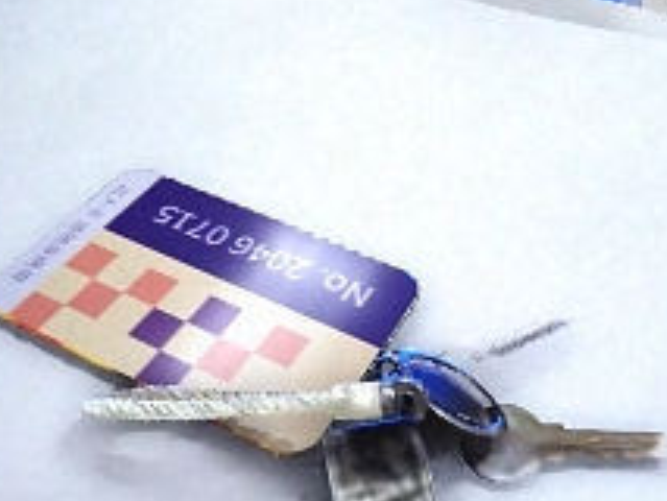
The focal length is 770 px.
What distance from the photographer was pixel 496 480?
0.176m

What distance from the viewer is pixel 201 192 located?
251 mm

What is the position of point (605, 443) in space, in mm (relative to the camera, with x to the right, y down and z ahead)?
(67, 47, 179)

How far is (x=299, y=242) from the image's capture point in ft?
0.764

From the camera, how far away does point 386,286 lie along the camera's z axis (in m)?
0.218

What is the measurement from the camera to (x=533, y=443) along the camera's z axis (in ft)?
0.596

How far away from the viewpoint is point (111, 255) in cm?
23.4

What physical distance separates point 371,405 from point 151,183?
0.402ft

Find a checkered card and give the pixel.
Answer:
(183,308)

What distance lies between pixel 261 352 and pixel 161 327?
0.095 feet

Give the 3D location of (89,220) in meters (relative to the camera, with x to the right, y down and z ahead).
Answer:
(-0.070, -0.008, 0.245)

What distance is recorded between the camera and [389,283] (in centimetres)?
21.9

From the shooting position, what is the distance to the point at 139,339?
0.695ft
